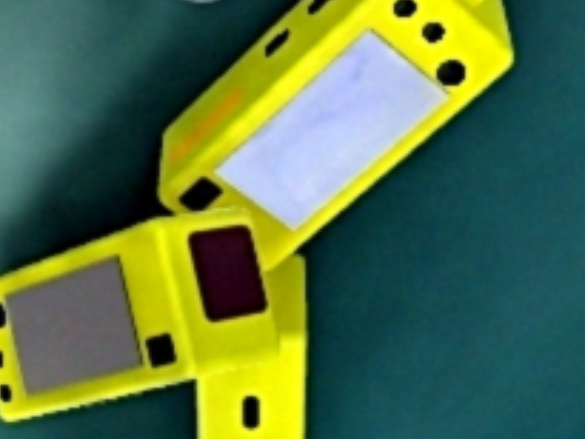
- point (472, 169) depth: 11.3 inches
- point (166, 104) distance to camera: 10.9 inches
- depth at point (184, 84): 10.8 inches
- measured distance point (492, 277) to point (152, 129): 2.9 inches
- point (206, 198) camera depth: 10.4 inches
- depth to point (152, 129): 11.0 inches
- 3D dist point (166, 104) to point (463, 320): 3.0 inches
